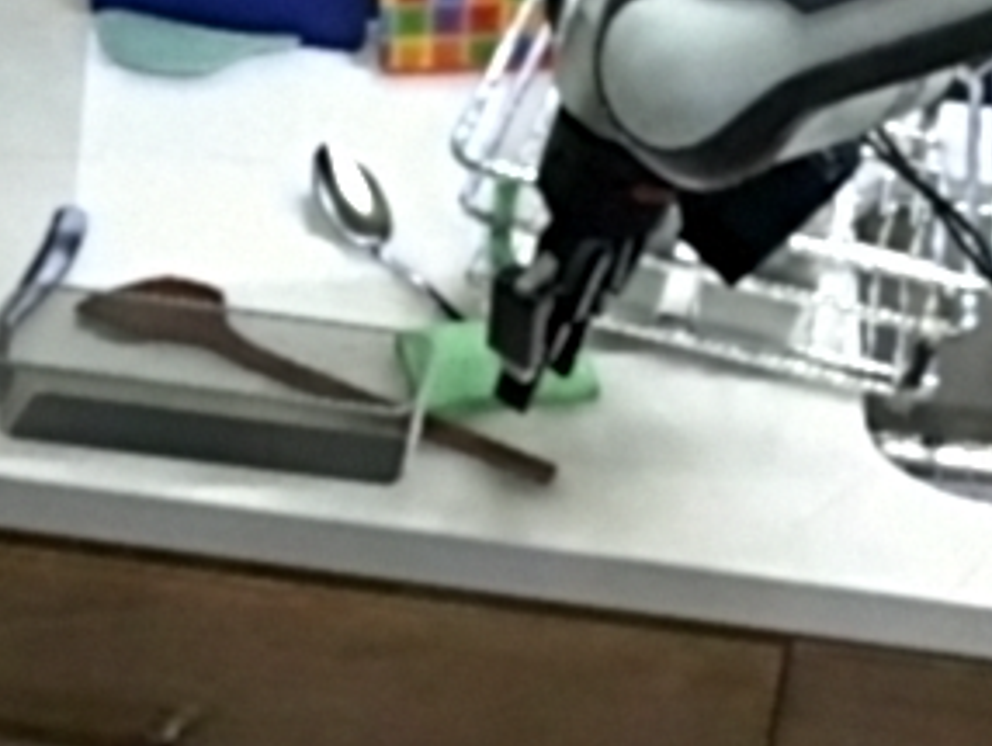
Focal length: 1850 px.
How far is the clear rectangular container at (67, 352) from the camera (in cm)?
102.9
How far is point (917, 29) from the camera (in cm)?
66.4
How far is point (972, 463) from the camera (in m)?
1.508
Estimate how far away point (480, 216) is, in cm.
109.7
